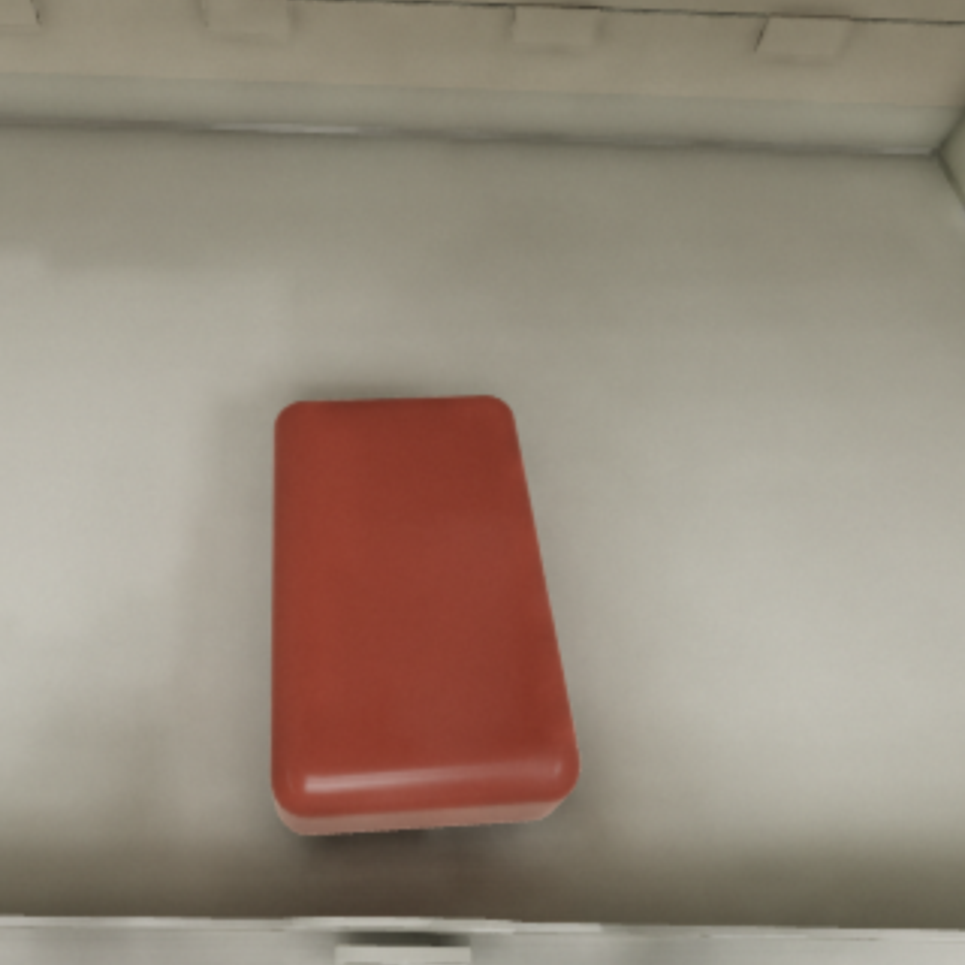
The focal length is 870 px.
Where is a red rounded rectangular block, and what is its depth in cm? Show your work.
Location: (393, 686)
Endpoints: (401, 398), (428, 825)
Apparent span = √((428 - 401)² + (825 - 398)²) = 428 px
Actual span ≈ 9.8 cm
Distance from the camera = focal length × actual span / apparent span = 870 × 9.8 / 428 = 19.9 cm
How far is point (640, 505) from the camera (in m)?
0.253
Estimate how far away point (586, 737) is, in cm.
21.3
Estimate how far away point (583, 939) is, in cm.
15.6
